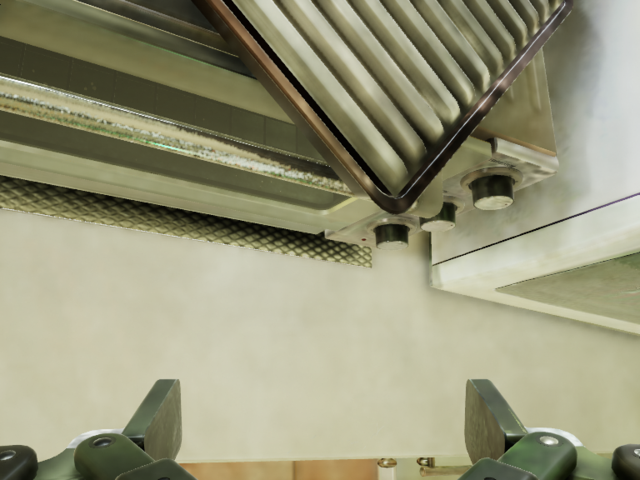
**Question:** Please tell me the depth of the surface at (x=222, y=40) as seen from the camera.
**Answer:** 30.8 centimetres

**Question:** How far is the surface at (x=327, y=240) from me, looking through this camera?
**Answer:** 62.0 centimetres

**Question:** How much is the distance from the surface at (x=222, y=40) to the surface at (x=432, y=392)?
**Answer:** 45.8 centimetres

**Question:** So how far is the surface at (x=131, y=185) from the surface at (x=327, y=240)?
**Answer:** 22.6 centimetres

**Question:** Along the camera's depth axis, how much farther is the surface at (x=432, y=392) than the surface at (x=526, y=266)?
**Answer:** 9.3 centimetres

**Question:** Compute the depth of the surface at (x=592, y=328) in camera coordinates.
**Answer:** 81.1 centimetres

